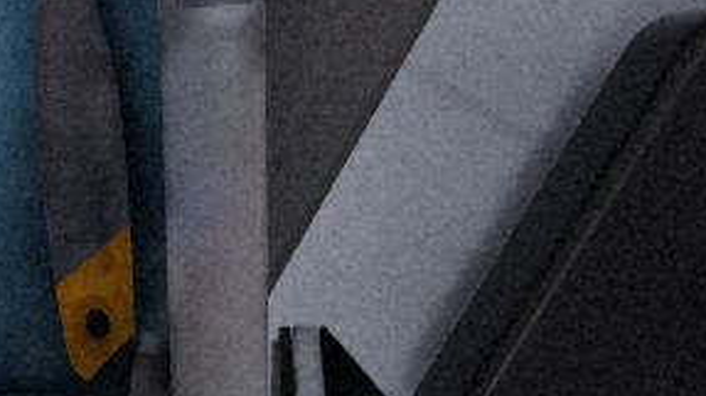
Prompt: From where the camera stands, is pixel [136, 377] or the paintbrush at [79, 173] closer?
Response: Pixel [136, 377]

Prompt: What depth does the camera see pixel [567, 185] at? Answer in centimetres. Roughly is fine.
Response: About 84 centimetres

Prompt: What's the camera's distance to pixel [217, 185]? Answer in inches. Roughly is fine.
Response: About 3 inches

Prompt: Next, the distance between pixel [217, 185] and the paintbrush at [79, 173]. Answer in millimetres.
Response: About 138 millimetres

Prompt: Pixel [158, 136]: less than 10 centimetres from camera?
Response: No

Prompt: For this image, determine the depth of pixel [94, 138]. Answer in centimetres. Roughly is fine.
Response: About 20 centimetres

